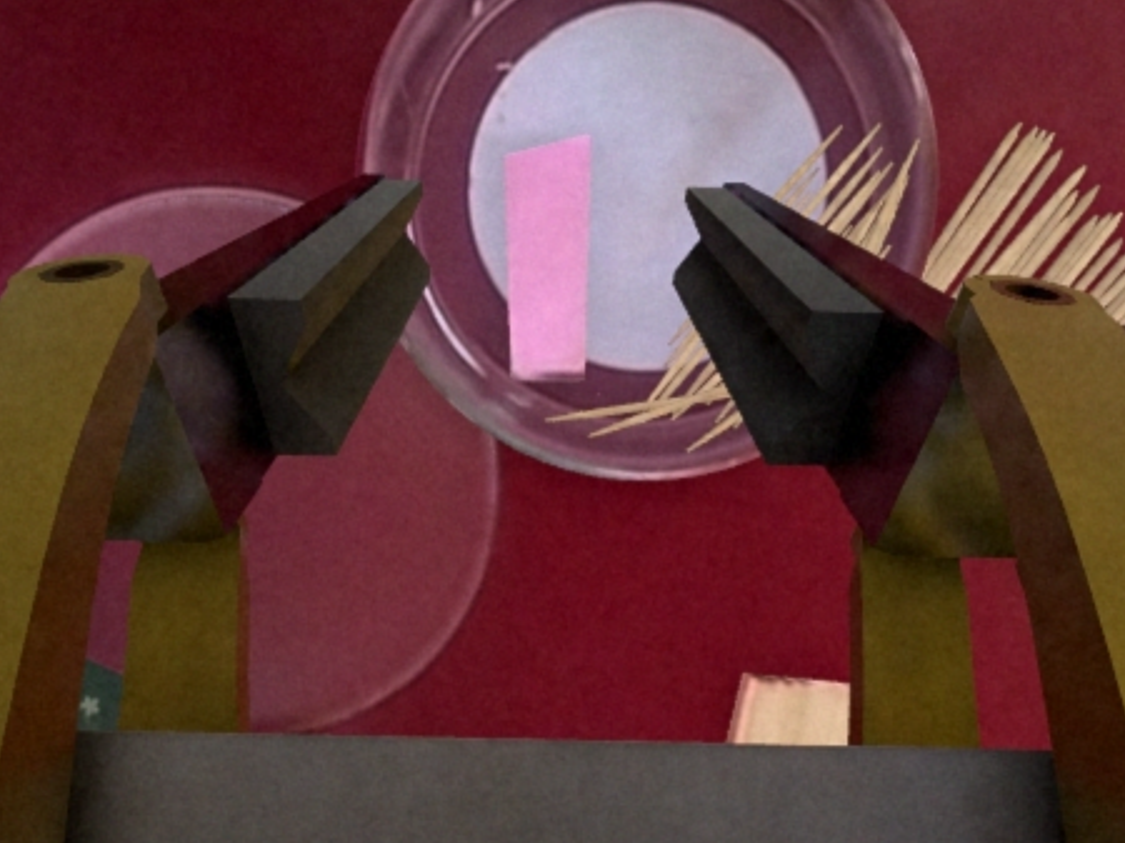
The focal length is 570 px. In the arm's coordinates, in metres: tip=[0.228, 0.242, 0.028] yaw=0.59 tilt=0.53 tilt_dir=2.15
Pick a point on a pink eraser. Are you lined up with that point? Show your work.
Pink eraser: pixel (563, 188)
Where the gripper would land: (551, 253)
Gap right in the picture ≈ 0.002 m
Gap up in the picture ≈ 0.016 m
Picture right, in the arm's axes = (cos(yaw), sin(yaw)) = (cos(0.59), sin(0.59)) = (0.831, 0.556)
Picture up, in the arm's axes = (-sin(yaw), cos(yaw)) = (-0.556, 0.831)
Move = gap right × picture right + gap up × picture up = 0.002 × (0.831, 0.556) + 0.016 × (-0.556, 0.831) = (-0.007, 0.014) m
Target = tip + move = (0.228, 0.242) + (-0.007, 0.014) = (0.221, 0.256) m
Distance to move = √((-0.007)² + 0.014²) = 0.016 m
Lined up (within 0.02 m)? 0.016 < 0.02, so yes
